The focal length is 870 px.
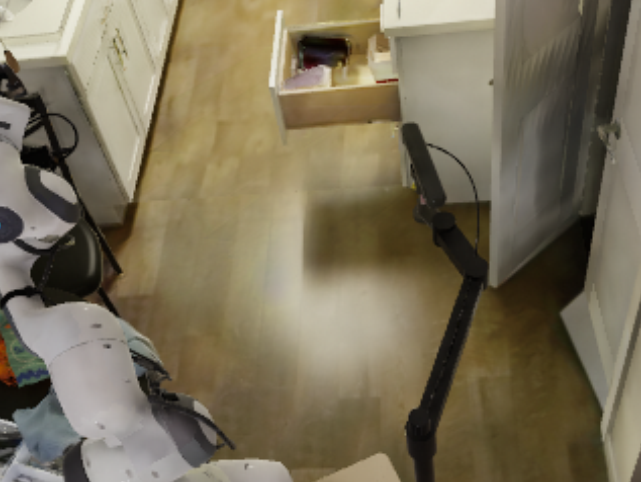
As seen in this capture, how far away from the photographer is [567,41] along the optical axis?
8.725 ft

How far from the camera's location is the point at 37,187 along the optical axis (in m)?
1.24

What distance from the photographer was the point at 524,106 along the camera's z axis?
267.6 centimetres

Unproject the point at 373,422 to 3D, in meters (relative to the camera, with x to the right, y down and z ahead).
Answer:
(0.180, 0.619, 2.957)

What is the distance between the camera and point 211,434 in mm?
1185

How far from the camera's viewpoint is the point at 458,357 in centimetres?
128.1

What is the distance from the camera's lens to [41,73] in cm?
312.8

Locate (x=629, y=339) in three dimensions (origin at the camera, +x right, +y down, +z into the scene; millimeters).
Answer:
(834, 265, 2337)

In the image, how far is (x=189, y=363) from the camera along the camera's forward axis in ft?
10.55

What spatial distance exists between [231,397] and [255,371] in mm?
132

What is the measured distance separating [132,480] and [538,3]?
6.009 ft

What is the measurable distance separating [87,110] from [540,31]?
1662 millimetres

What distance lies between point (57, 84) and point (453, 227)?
2146mm

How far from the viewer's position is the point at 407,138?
56.78 inches

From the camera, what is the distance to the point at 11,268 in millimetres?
1298

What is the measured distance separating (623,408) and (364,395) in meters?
0.88

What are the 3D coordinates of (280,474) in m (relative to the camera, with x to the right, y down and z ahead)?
(-0.068, 0.394, 1.455)
